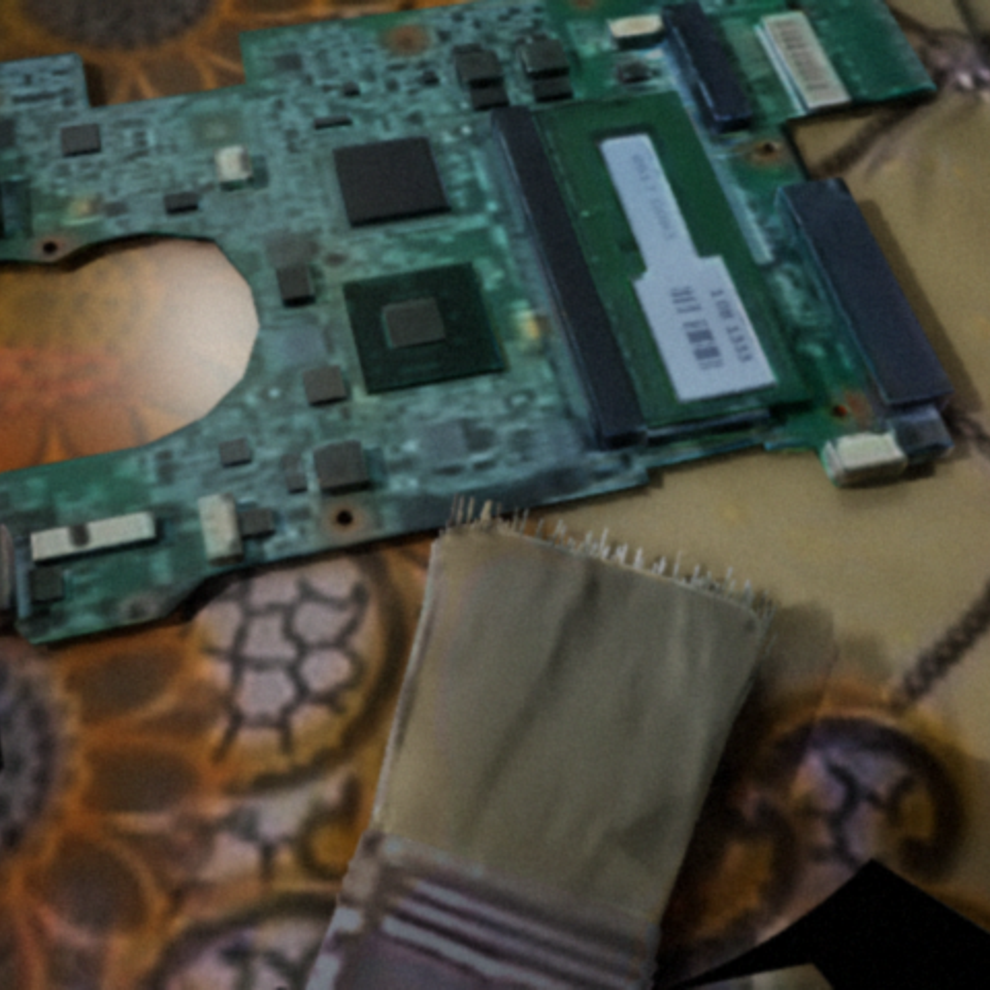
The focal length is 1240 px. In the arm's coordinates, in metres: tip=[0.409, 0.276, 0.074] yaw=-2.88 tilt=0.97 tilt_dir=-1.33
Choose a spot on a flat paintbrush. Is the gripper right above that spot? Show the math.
Flat paintbrush: pixel (526, 745)
Where the gripper would land: (482, 845)
Offset right in the picture ≈ 0.005 m
Offset up in the picture ≈ 0.012 m
Picture right, in the arm's axes = (cos(yaw), sin(yaw)) = (cos(-2.88), sin(-2.88)) = (-0.966, -0.259)
Picture up, in the arm's axes = (-sin(yaw), cos(yaw)) = (0.259, -0.966)
Move = offset right · picture right + offset up · picture up = 0.005 · (-0.966, -0.259) + 0.012 · (0.259, -0.966) = (-0.002, -0.013) m
Target = tip + move = (0.409, 0.276) + (-0.002, -0.013) = (0.407, 0.263) m
Distance to move = √((-0.002)² + (-0.013)²) = 0.013 m
Lined up (within 0.02 m)? 0.013 < 0.02, so yes
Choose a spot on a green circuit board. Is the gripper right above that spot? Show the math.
Green circuit board: pixel (380, 234)
Where the gripper would land: (482, 845)
Offset right in the picture ≈ -0.017 m
Offset up in the picture ≈ 0.107 m
Picture right, in the arm's axes = (cos(yaw), sin(yaw)) = (cos(-2.88), sin(-2.88)) = (-0.966, -0.259)
Picture up, in the arm's axes = (-sin(yaw), cos(yaw)) = (0.259, -0.966)
Move = offset right · picture right + offset up · picture up = -0.017 · (-0.966, -0.259) + 0.107 · (0.259, -0.966) = (0.044, -0.099) m
Target = tip + move = (0.409, 0.276) + (0.044, -0.099) = (0.453, 0.177) m
Distance to move = √(0.044² + (-0.099)²) = 0.108 m
Lined up (within 0.02 m)? 0.108 ≥ 0.02, so no
